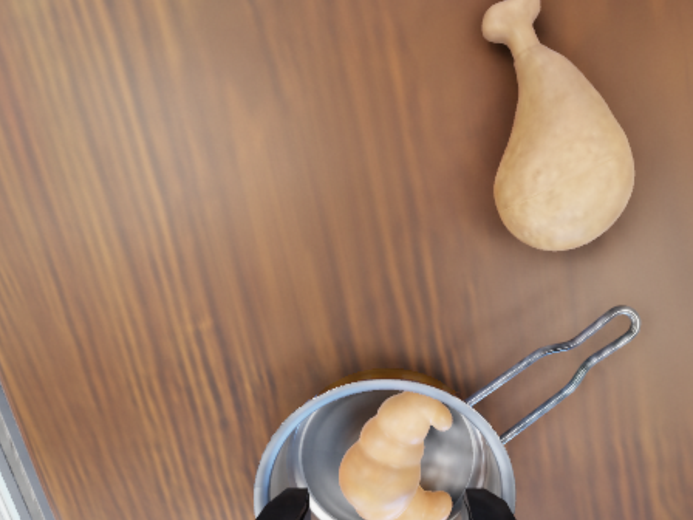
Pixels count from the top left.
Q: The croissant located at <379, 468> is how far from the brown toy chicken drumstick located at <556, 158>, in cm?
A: 12.6 cm
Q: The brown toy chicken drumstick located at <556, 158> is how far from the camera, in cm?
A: 11.7 cm
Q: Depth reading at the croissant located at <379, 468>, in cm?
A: 14.1 cm
